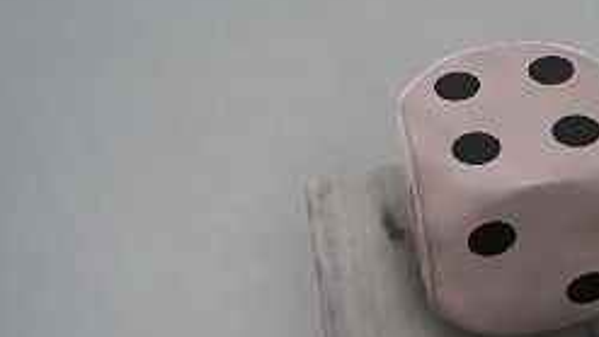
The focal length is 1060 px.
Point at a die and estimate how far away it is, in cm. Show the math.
Pixel: (546, 250)
Edges: (503, 43), (551, 329)
Size in pixels = √((551 − 503)² + (329 − 43)²) = 290 px
True size ≈ 3.6 cm
Depth = focal length × true size ÷ size in pixels = 1060 × 3.6 ÷ 290 = 13.2 cm
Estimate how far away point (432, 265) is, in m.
0.121
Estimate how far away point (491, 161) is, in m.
0.118
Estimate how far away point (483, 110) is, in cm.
12.4
